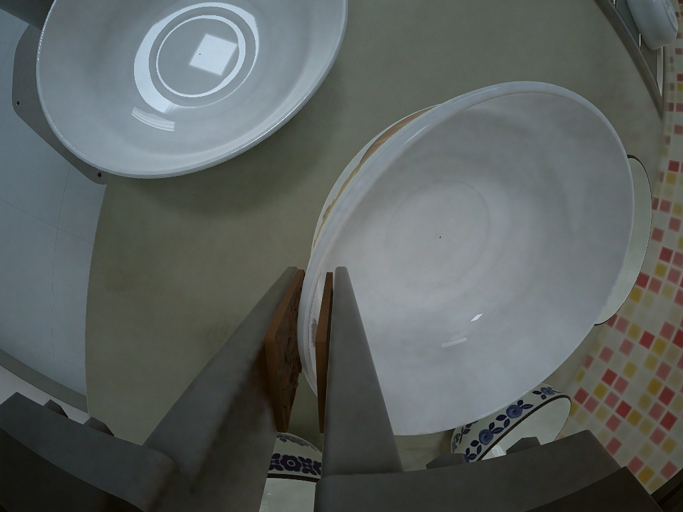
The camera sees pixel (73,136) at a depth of 3.4in.
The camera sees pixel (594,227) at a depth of 4.1in.
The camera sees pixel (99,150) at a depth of 3.8in.
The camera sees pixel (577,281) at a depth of 4.7in.
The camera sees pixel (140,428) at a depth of 7.8in.
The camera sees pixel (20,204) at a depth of 26.6in.
